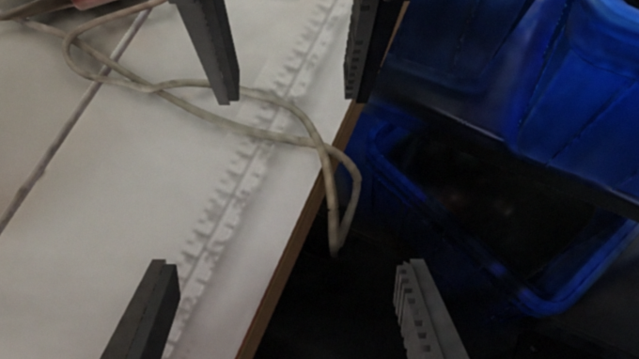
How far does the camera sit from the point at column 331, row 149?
22 cm
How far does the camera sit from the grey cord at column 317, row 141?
22 cm
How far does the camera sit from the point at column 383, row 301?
97 cm
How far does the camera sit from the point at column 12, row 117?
23 cm
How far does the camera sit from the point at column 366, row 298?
97 cm
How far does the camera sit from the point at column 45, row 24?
25 cm
